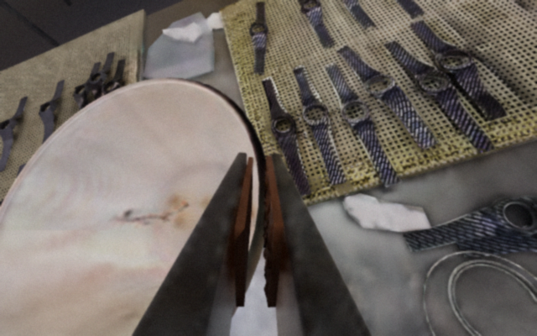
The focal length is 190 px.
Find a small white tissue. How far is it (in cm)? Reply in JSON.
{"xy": [391, 220], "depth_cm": 21.4}
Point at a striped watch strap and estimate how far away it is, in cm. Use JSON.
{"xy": [426, 34], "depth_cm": 28.8}
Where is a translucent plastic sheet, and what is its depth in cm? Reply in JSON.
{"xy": [171, 58], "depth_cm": 41.7}
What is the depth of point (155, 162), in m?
0.157
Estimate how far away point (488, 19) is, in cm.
27.9
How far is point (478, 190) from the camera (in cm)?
21.6
